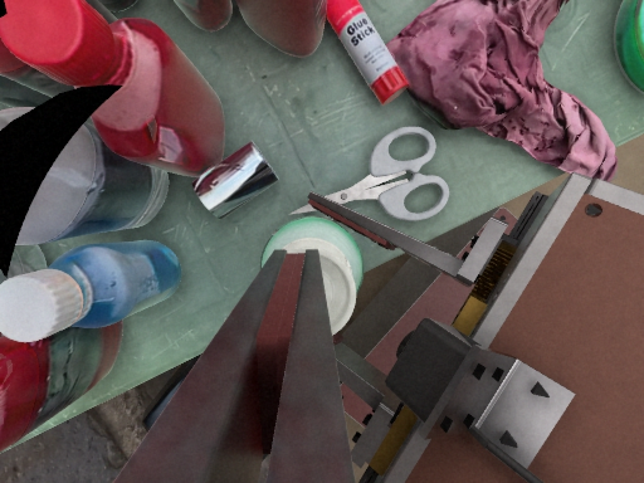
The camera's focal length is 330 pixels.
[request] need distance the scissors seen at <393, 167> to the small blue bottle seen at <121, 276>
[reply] 207 mm
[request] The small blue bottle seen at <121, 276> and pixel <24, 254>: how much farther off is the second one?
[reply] 57 mm
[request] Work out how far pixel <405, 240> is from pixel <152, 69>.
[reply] 141 mm
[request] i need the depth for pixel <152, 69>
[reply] 155 mm
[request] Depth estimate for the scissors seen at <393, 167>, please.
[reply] 265 mm
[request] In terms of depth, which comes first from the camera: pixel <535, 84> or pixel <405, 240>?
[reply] Pixel <405, 240>
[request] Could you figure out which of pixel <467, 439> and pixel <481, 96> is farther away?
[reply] Pixel <481, 96>
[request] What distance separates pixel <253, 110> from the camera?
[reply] 269 mm
